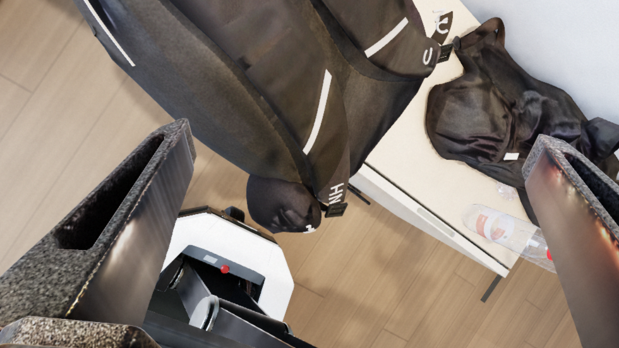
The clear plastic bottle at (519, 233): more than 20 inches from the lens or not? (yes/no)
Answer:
yes
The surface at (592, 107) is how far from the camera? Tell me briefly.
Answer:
The depth is 30.4 inches.
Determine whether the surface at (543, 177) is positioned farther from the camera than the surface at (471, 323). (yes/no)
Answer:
no
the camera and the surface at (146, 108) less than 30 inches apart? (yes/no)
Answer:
no
